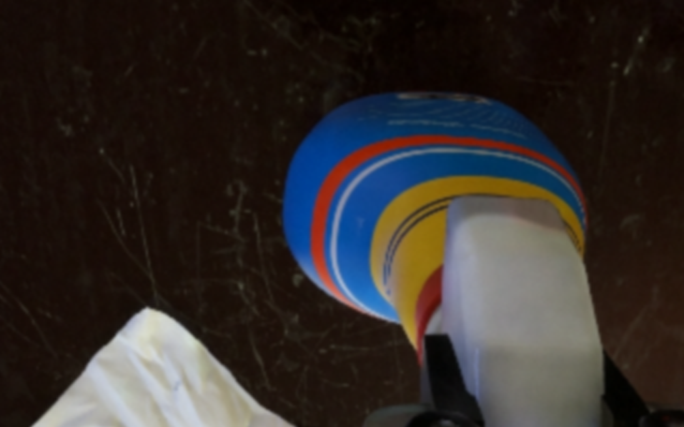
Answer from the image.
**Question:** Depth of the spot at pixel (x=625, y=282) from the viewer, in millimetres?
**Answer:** approx. 443 millimetres

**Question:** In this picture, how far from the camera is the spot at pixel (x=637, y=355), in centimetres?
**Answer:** approx. 45.3 centimetres

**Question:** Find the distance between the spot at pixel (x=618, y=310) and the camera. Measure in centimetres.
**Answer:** approx. 44.7 centimetres

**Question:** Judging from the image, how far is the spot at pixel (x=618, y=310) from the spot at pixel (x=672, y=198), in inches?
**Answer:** approx. 2.6 inches

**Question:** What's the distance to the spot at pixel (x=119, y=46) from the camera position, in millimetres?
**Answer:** approx. 416 millimetres

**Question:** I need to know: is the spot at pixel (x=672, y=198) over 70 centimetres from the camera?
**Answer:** no

